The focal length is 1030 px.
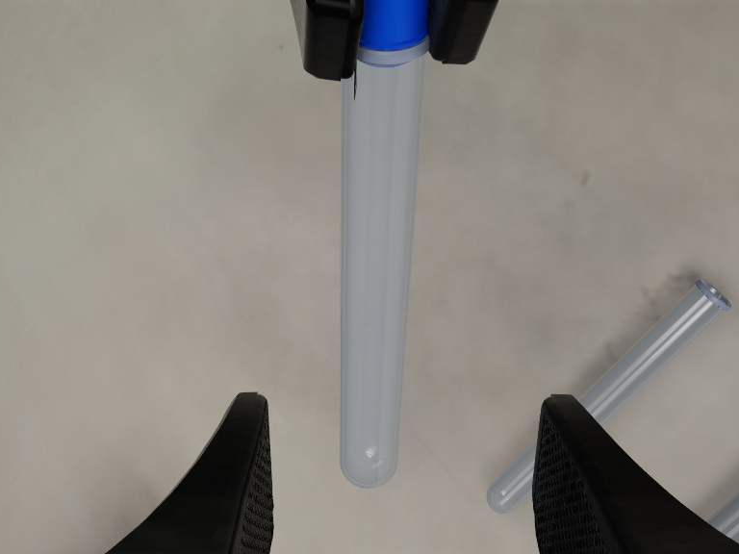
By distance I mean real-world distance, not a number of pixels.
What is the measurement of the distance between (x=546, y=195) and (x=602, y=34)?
0.208ft

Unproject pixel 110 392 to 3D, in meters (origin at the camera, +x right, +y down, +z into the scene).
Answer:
(-0.132, 0.059, 0.522)

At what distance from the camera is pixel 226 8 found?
51.3 centimetres

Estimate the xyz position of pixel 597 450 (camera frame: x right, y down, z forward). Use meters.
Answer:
(0.033, 0.025, 0.149)

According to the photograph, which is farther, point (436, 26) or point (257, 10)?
point (257, 10)

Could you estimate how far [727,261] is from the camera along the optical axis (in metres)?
0.35

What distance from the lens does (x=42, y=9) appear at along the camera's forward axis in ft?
2.00

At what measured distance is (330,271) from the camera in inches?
17.66

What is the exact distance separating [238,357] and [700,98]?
23.0 centimetres

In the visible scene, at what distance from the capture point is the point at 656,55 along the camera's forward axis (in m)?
0.37

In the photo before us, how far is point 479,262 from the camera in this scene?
1.329ft

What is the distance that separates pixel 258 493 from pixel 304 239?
310 millimetres

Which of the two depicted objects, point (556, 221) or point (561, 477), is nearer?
point (561, 477)

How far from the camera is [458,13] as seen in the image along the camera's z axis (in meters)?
0.13

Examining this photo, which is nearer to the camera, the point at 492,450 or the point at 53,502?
the point at 492,450

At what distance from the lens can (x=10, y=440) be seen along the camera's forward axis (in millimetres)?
565

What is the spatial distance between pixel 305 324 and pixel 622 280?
0.477 feet
